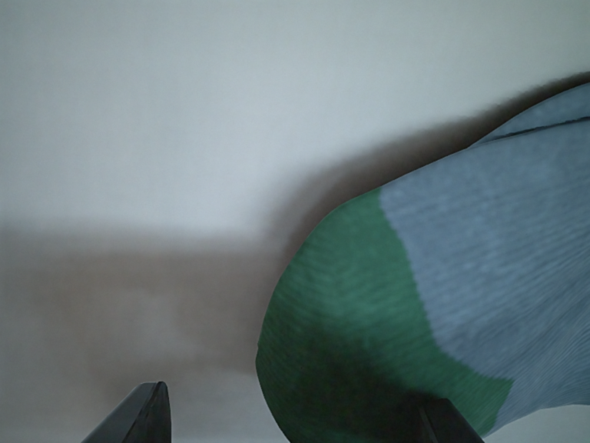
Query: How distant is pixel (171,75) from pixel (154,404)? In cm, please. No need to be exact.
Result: approx 5 centimeters
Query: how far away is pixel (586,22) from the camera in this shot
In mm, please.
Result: Estimated at 88 millimeters.
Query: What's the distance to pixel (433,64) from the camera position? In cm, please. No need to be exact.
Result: That's 9 centimeters.
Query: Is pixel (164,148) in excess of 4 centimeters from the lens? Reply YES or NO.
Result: YES
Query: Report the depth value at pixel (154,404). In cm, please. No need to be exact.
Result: 11 centimeters or so.
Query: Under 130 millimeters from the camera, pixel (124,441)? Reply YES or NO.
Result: YES
